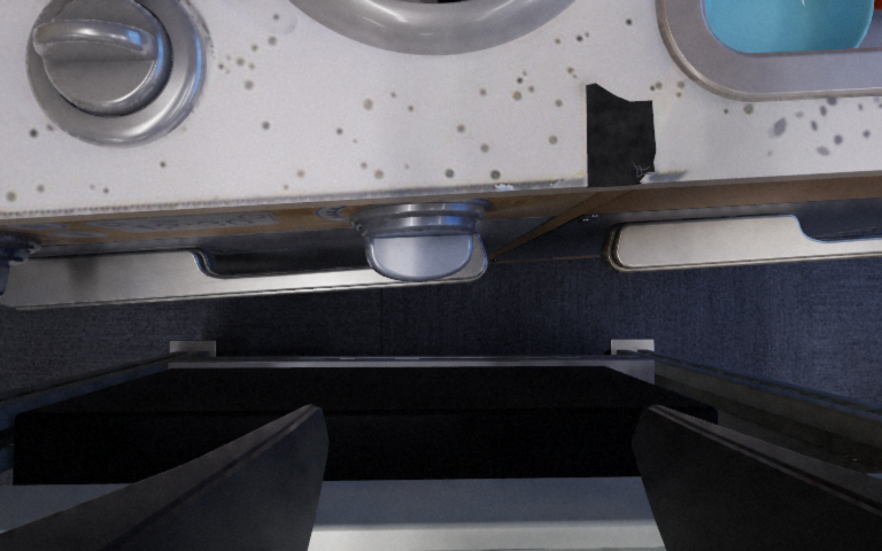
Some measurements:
Is the dial at (123, 49) on the gripper's right or left side?
Confirmed: left.

Which way should I jog the tool to line it up with pixel (508, 203), left or right?
Going by the photo, right.

10cm forward along the gripper axis — would that still leave it short of pixel (737, 382)? Write 1 for yes and 0 for no.
1

How far is pixel (77, 390) from the end of the gripper fingers? Roughly is fine.
About 40cm straight-line.

